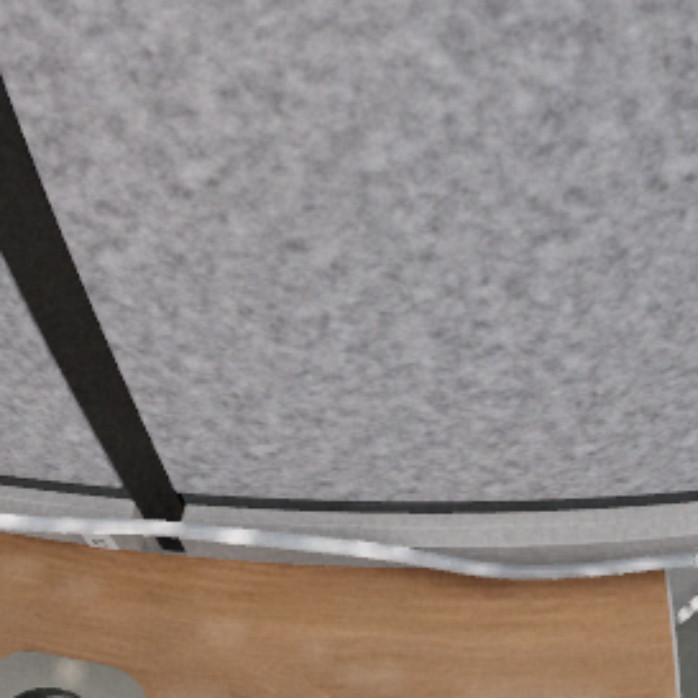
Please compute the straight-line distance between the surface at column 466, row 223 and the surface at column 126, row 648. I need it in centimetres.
20.4

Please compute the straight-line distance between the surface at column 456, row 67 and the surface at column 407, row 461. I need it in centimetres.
13.4

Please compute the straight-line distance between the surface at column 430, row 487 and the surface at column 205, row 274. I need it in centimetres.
11.6

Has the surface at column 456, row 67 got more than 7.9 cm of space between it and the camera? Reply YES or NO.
YES.

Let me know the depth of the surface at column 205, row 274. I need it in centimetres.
15.9

